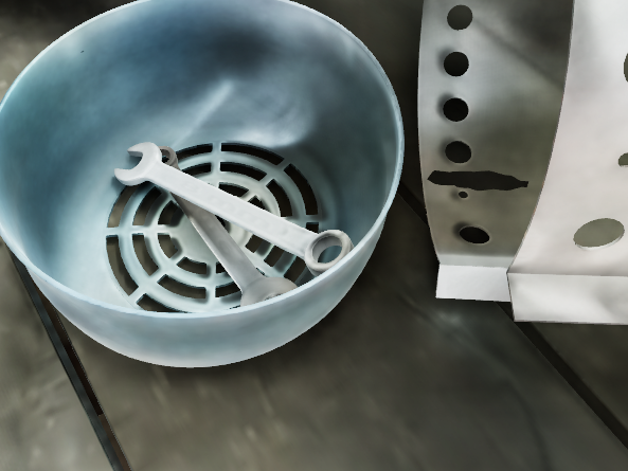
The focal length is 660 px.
what is distance between the spot at pixel (35, 71) and the blue grey bowl @ (353, 149)
Measure in centimeters. Return JSON.
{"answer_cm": 12.8}
what is distance between the spot at pixel (432, 158) and the silver combination wrench @ (307, 251)
Measure in centimeters. Return JSON.
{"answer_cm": 10.7}
what is distance between the spot at pixel (328, 266) and the spot at pixel (623, 11)
Measure in centimeters. Return JSON.
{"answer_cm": 11.2}
